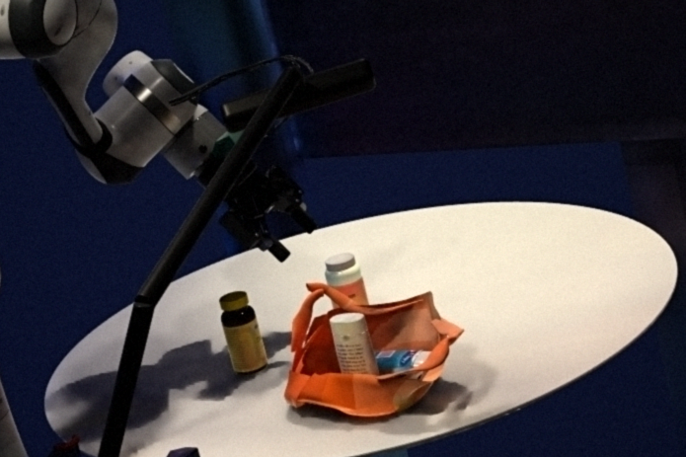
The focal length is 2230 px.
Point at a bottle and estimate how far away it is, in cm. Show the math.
Location: (242, 331)
Edges: (236, 310), (252, 373)
Apparent size = sqrt((252 - 236)^2 + (373 - 310)^2) = 65 px
Physical size ≈ 9.2 cm
Depth = focal length * physical size / apparent size = 2230 * 9.2 / 65 = 315.6 cm
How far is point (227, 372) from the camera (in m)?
3.08
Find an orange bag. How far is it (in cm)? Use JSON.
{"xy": [392, 329], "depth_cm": 295.1}
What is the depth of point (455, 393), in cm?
282.6
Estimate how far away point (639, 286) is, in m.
3.02
